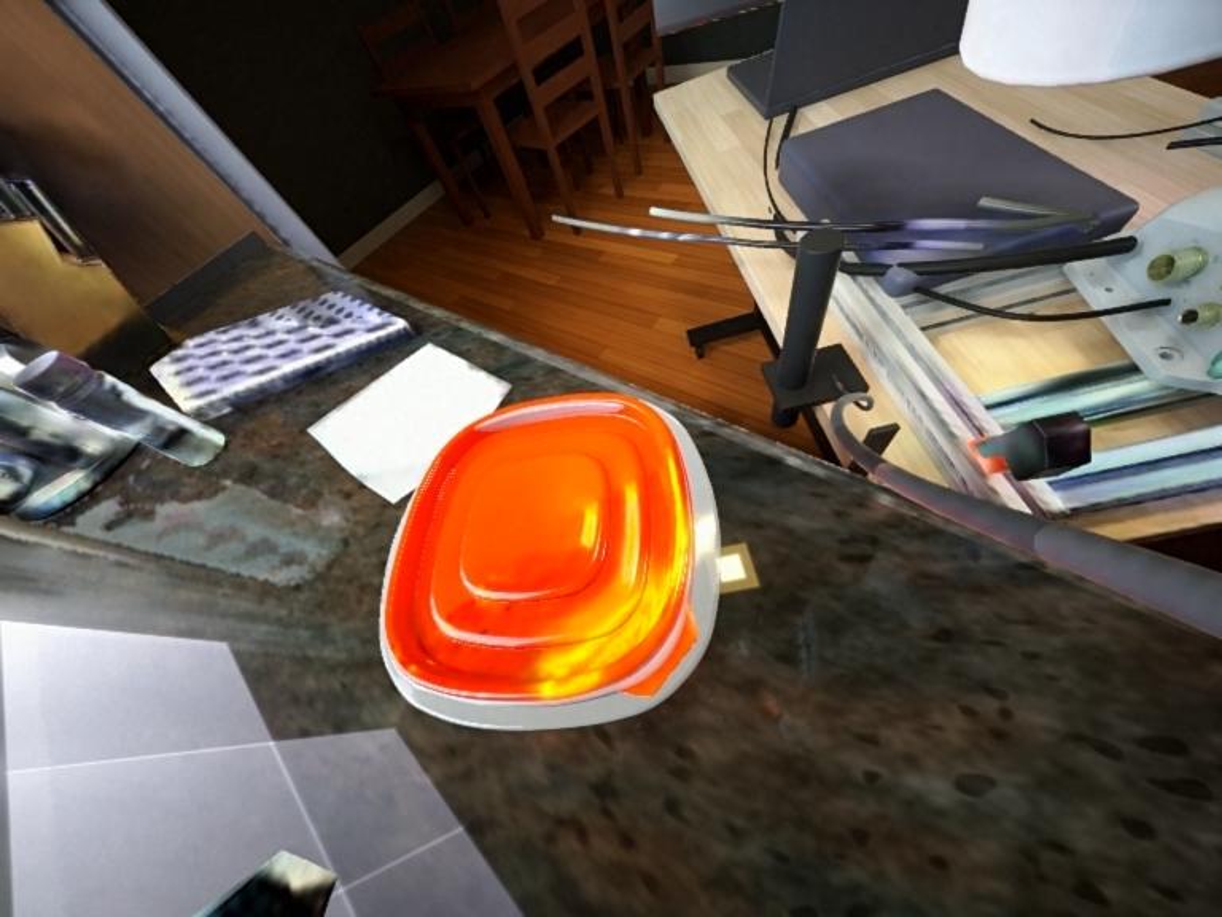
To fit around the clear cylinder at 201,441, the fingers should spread 46 mm.
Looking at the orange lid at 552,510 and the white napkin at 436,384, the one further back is the white napkin.
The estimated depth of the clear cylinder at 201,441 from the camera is 437 mm.
